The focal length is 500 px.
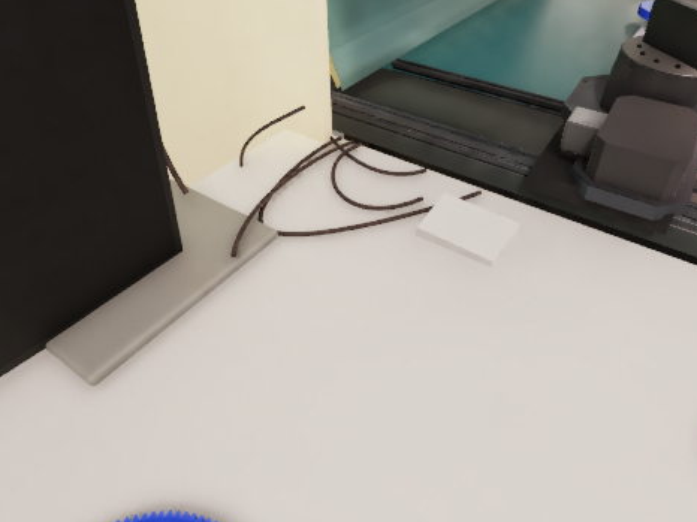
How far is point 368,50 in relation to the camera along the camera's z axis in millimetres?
693

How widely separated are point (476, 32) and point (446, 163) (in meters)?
0.450

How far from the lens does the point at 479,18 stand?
0.956m

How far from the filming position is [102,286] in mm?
420

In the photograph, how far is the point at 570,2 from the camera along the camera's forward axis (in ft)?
3.414

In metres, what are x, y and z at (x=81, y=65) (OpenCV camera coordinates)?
(-0.160, -0.120, 0.300)

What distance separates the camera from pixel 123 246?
0.413 m

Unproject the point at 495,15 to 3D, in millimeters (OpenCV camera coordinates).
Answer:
(312, -518, 970)

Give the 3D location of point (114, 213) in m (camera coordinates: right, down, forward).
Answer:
(-0.175, -0.039, 0.386)

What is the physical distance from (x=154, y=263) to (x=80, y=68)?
195 millimetres

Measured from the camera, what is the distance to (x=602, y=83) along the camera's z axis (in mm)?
616

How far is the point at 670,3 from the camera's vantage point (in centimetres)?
48.7

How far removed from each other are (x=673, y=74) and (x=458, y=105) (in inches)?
10.79

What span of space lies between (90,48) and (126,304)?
0.696 feet

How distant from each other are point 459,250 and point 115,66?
1.070 feet

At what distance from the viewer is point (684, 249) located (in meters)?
0.491

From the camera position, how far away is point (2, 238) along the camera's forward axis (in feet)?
1.073

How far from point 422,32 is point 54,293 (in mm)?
665
